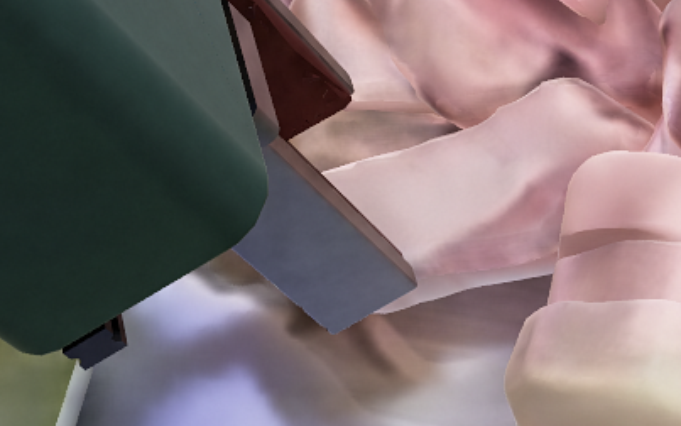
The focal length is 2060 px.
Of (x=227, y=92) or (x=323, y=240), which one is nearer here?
(x=227, y=92)

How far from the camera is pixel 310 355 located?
0.408m

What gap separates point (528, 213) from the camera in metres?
0.369

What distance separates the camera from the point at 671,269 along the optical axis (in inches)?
13.18

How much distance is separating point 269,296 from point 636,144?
8.7cm

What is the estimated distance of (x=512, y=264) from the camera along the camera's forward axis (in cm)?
36.8

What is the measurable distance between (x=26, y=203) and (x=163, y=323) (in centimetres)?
17.0

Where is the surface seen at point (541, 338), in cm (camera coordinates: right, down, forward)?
(3.2, 2.0, 32.5)

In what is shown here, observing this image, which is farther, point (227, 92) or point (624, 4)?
point (624, 4)

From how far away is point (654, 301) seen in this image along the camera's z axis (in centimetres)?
32.4

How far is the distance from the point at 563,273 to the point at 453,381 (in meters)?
0.062

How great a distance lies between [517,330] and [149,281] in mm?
159

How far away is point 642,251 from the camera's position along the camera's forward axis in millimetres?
339

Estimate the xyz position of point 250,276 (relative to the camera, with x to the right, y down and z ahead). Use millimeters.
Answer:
(-18, 13, 423)

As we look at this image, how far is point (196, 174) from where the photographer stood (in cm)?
25.3

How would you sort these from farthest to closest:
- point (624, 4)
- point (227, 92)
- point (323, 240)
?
point (624, 4)
point (323, 240)
point (227, 92)

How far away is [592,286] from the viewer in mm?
339

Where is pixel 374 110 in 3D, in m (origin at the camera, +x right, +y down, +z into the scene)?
(0.007, -0.020, 0.401)

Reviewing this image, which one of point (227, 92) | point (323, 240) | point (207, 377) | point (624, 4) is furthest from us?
point (207, 377)

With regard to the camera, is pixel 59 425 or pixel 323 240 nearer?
pixel 323 240

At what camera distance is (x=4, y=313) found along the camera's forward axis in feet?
0.858

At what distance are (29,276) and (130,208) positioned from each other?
1.6cm
